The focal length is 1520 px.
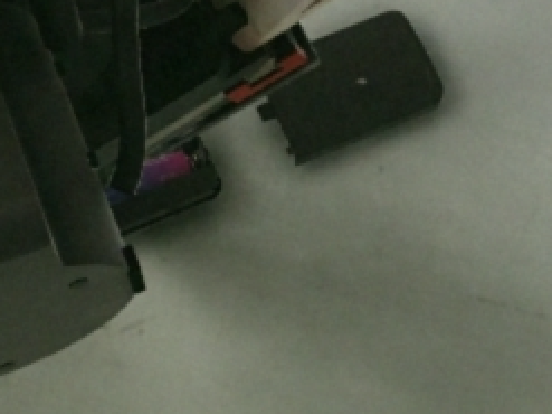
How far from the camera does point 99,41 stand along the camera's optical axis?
13.25 inches

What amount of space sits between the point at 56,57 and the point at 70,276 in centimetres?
8.7

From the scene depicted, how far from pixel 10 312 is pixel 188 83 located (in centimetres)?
10.5

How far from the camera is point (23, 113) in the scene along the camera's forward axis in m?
0.256

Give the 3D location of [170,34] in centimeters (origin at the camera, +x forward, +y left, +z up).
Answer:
(35.2, 2.4, 4.0)

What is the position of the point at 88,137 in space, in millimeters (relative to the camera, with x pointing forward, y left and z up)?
(355, 44, 16)

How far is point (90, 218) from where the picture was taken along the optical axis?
257 millimetres

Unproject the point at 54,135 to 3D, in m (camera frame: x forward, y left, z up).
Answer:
(0.260, 0.038, 0.012)

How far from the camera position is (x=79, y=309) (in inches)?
10.67

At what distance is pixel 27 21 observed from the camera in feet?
0.889

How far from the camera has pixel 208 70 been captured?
34.7cm

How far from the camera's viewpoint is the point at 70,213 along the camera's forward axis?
25.4 centimetres

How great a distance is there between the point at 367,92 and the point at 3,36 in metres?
0.250

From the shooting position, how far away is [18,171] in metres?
0.231

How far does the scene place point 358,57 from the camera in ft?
1.651
